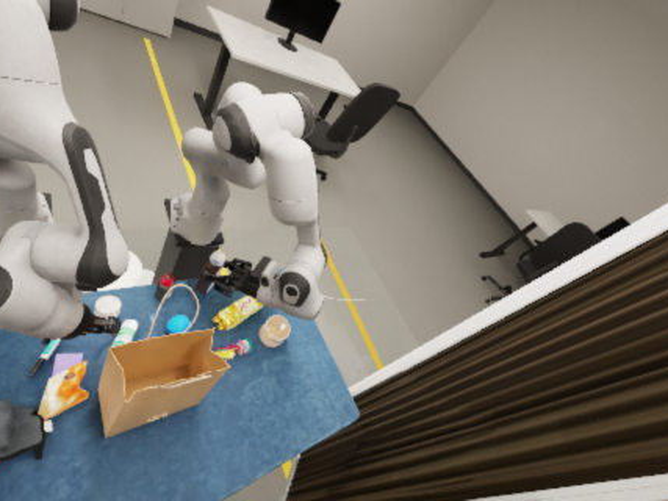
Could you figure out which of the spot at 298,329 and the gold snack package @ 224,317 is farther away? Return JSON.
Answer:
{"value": "spot at 298,329"}
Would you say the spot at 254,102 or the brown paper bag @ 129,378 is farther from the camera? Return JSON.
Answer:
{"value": "brown paper bag @ 129,378"}
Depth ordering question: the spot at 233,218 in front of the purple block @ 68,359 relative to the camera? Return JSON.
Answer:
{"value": false}
